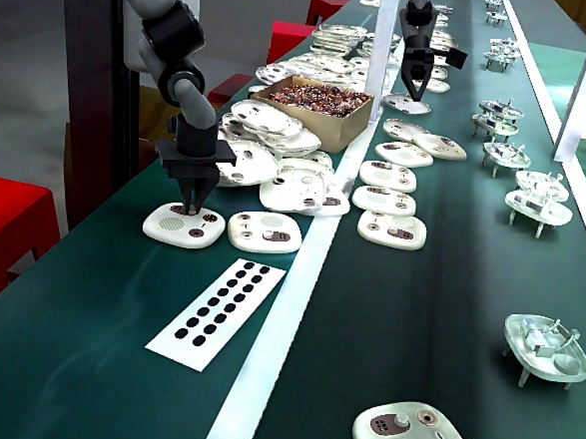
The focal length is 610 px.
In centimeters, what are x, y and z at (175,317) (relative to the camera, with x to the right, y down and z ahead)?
(-13.6, 11.3, 70.6)

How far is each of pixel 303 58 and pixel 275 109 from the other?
23.49 inches

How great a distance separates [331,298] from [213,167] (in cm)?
24.2

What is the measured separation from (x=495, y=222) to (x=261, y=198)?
0.400 meters

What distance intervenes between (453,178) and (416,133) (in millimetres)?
213

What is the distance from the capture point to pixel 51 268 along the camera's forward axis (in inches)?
29.76

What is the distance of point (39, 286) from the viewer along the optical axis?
0.723 meters

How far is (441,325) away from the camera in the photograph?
0.767 metres

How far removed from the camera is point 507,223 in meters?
1.038

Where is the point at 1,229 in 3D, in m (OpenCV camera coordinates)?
(-0.639, 0.023, 1.341)

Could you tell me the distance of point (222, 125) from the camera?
116.2cm

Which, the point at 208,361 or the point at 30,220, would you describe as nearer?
the point at 208,361

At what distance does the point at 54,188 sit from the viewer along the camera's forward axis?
8.065 ft

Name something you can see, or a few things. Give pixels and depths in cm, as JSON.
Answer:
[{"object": "white sheet", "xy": [213, 316], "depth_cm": 71.4}, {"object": "white rounded plate", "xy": [290, 197], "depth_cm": 98.0}]

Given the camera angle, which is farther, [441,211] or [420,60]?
[420,60]

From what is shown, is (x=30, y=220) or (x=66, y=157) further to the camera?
(x=66, y=157)

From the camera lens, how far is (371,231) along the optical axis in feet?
3.058

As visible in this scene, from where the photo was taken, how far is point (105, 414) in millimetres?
573
